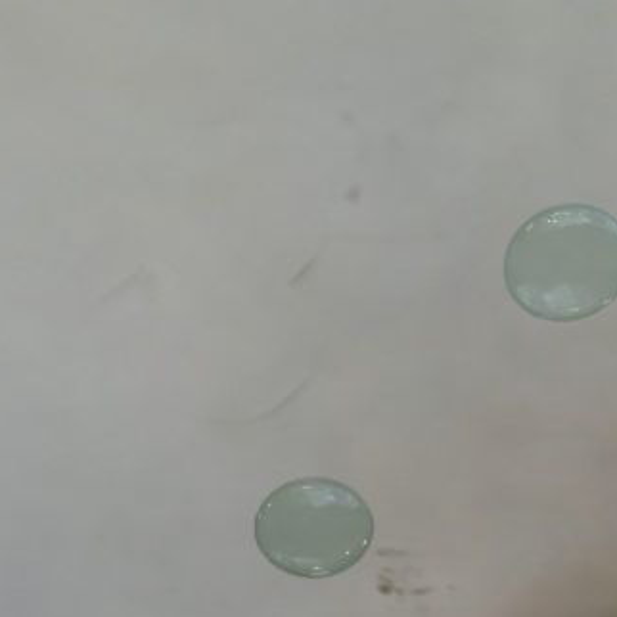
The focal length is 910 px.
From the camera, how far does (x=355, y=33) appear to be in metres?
0.12

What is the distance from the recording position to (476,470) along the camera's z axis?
15.9cm

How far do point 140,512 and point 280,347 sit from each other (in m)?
0.04

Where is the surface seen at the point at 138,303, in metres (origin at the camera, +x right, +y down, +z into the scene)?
(-0.027, -0.001, 0.142)

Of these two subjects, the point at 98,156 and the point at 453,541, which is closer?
the point at 98,156

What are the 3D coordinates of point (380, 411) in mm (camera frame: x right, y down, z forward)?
(12, 17, 152)

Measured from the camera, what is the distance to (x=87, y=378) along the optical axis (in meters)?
0.15

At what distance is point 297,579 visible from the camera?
0.557 ft

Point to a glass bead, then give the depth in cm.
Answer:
(560,259), 13.0 cm

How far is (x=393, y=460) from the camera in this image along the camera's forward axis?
0.516ft

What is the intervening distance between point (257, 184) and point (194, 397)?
0.128ft

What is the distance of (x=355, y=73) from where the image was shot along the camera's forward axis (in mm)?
126

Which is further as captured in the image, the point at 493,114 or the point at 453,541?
the point at 453,541

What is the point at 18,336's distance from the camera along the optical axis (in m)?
0.14

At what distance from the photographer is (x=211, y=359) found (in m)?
0.15

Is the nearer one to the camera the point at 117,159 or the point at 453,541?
the point at 117,159

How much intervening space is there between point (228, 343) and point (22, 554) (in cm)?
5.9
